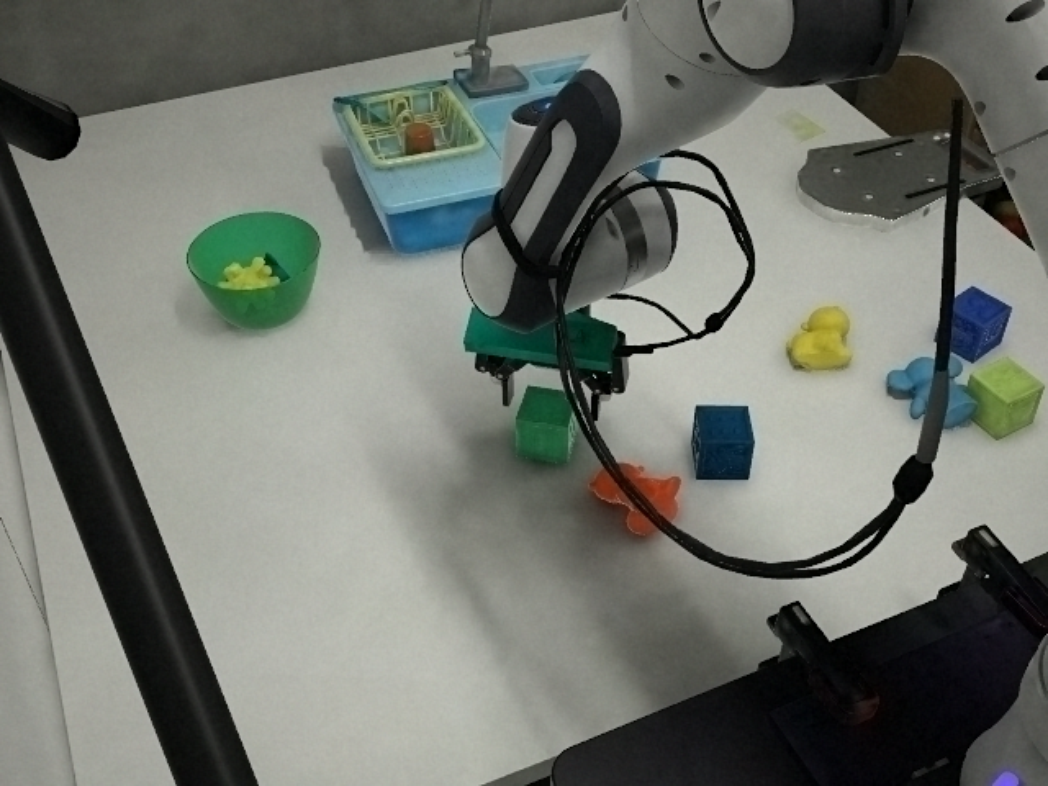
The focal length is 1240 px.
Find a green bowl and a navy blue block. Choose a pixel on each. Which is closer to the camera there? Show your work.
Green bowl: pixel (207, 261), depth ≈ 145.4 cm
Navy blue block: pixel (726, 439), depth ≈ 122.6 cm
Compare the depths: 122.6 < 145.4
Answer: navy blue block
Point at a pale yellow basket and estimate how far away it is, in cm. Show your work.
Location: (362, 138)
Edges: (355, 136), (469, 116)
Size in the image = √((469 - 355)² + (136 - 116)²) = 116 px
Physical size ≈ 14.9 cm
Distance from the camera = focal length × physical size / size in the image = 1240 × 14.9 / 116 = 159.3 cm
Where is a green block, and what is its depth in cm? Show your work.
Location: (549, 431)
Edges: (540, 460), (552, 389)
Size in the image = √((552 - 540)² + (460 - 389)²) = 72 px
Physical size ≈ 7.4 cm
Distance from the camera = focal length × physical size / size in the image = 1240 × 7.4 / 72 = 127.4 cm
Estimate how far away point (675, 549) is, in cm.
119.3
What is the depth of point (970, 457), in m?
1.280
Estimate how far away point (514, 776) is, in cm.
102.4
